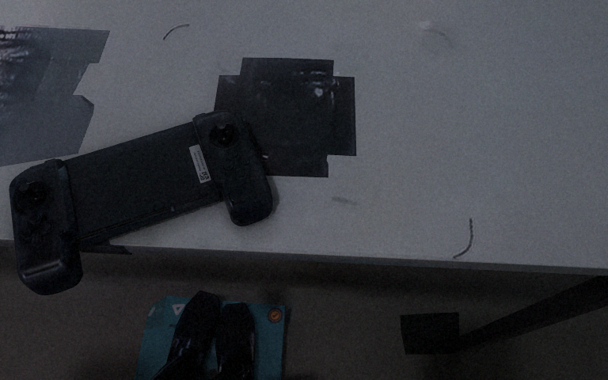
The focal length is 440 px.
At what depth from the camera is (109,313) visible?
1.117 m

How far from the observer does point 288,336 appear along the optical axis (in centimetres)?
109.3

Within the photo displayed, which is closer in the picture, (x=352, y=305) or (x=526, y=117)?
(x=526, y=117)

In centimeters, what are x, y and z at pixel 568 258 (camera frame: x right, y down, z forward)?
(23.6, 6.1, 39.8)

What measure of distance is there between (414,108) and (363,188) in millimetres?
113

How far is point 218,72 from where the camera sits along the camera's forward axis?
1.625 ft

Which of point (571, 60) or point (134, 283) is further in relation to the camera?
point (134, 283)

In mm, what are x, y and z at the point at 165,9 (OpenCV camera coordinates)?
(-168, -220, 541)

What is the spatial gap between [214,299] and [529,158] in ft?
2.682

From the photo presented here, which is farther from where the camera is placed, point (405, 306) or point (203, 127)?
point (405, 306)

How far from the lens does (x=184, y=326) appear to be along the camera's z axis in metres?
1.035

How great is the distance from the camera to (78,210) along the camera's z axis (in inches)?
15.79

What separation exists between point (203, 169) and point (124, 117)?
117 millimetres

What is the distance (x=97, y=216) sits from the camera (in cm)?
39.9

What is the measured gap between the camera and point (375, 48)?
513 mm

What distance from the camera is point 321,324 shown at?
1.108 m

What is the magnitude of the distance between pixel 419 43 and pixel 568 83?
0.555ft

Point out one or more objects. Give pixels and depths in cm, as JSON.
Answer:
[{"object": "black controller", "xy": [44, 200], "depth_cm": 39.6}]
